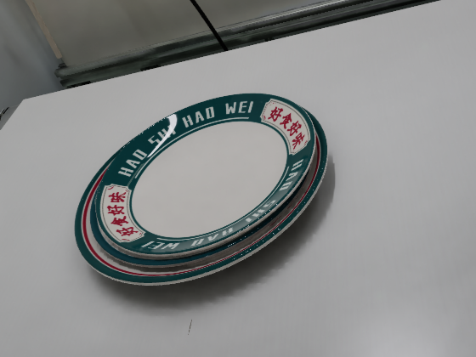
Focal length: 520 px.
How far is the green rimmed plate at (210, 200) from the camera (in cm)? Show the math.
Real size ≈ 17.8 cm
Edge pixels: (100, 227), (311, 121)
Size in pixels = sqrt((311 - 100)^2 + (227 - 121)^2) = 236 px
Distance from the camera = focal length * real size / size in pixels = 520 * 17.8 / 236 = 39.2 cm
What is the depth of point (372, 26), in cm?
54.5
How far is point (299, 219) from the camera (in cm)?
37.0
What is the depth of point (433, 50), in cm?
47.8
